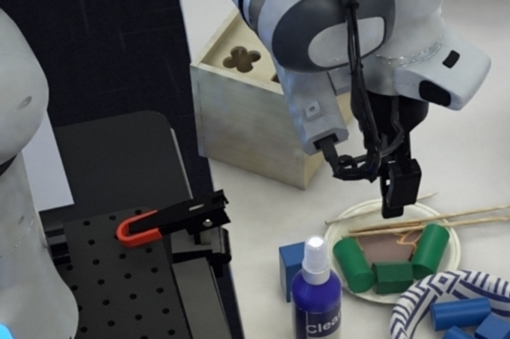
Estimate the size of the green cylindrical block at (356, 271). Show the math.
Real size ≈ 6.3 cm
Endpoints: (341, 239), (366, 291)
Size in the image = sqrt((366 - 341)^2 + (291 - 239)^2) = 58 px
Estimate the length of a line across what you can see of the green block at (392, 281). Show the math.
Real size ≈ 3.3 cm
Endpoints: (391, 261), (393, 293)
Size in the image = sqrt((393 - 391)^2 + (293 - 261)^2) = 32 px
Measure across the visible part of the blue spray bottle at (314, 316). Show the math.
Real size ≈ 4.8 cm
Endpoints: (291, 316), (341, 316)
Size in the image = 341 - 291 = 50 px
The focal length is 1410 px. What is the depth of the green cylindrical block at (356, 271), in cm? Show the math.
Depth = focal length * real size / size in the image = 1410 * 6.3 / 58 = 153.2 cm
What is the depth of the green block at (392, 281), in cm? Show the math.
Depth = focal length * real size / size in the image = 1410 * 3.3 / 32 = 145.4 cm
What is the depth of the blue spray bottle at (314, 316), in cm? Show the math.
Depth = focal length * real size / size in the image = 1410 * 4.8 / 50 = 135.4 cm
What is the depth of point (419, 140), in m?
1.618
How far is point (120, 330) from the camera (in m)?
1.282
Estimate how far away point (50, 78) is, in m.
2.780
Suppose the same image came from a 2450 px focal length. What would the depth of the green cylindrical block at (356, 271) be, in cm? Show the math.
Depth = focal length * real size / size in the image = 2450 * 6.3 / 58 = 266.1 cm
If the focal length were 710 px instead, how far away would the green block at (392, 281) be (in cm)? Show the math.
Depth = focal length * real size / size in the image = 710 * 3.3 / 32 = 73.2 cm
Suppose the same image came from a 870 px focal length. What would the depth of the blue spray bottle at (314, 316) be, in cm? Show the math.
Depth = focal length * real size / size in the image = 870 * 4.8 / 50 = 83.5 cm
